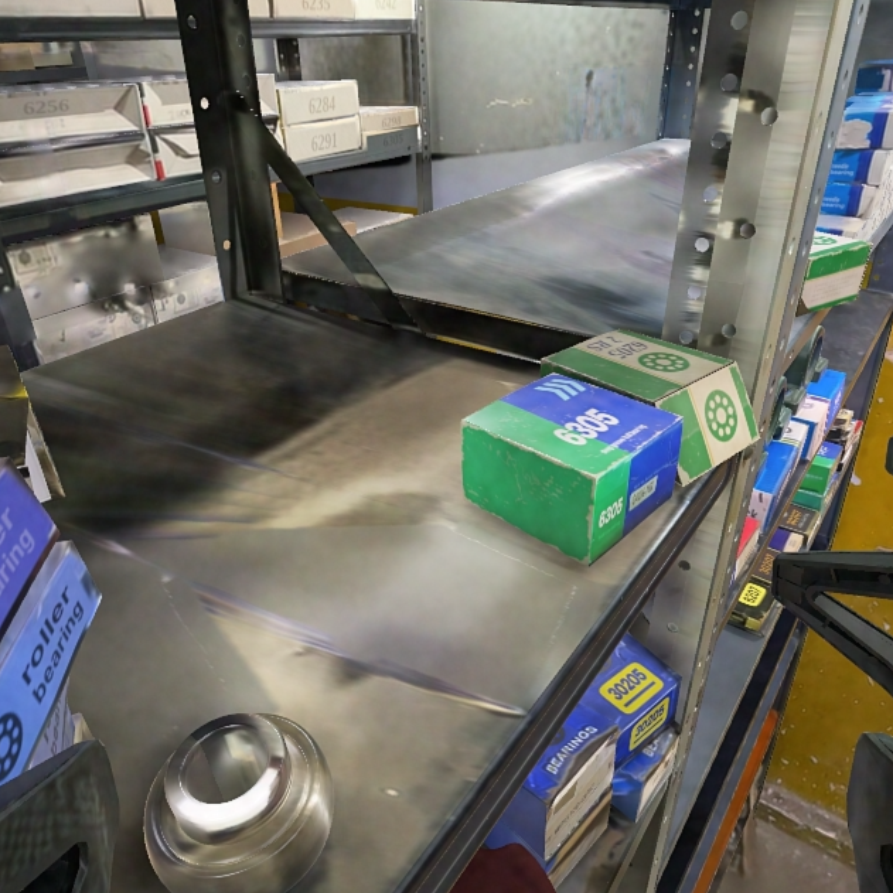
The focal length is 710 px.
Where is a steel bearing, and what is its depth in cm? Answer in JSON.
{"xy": [252, 780], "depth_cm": 19.8}
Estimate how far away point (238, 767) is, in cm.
19.4
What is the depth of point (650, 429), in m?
0.289
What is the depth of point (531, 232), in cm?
68.7
